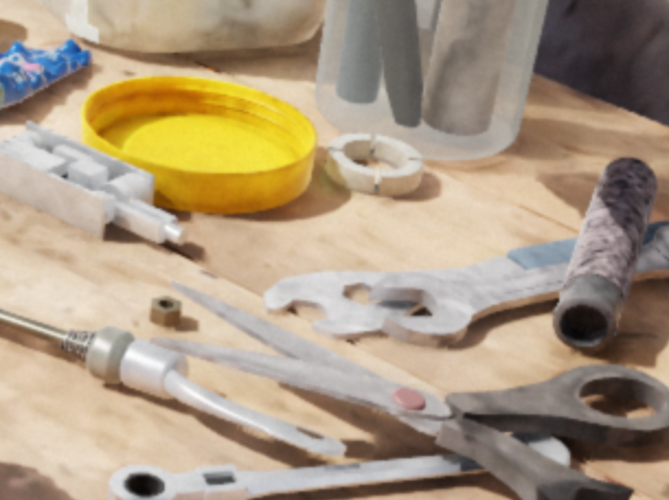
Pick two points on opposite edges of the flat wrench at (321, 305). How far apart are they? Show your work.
True size ~ 5.7 cm
Edge pixels: (263, 305), (423, 305)
Apparent size = 423 - 263 = 160 px
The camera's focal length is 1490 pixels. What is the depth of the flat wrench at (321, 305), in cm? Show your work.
Distance from the camera = focal length * true size / apparent size = 1490 * 5.7 / 160 = 53.1 cm
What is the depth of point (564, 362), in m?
0.509
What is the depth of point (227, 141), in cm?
60.3
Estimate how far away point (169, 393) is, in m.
0.435
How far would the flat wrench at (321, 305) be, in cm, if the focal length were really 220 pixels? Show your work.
Distance from the camera = focal length * true size / apparent size = 220 * 5.7 / 160 = 7.8 cm
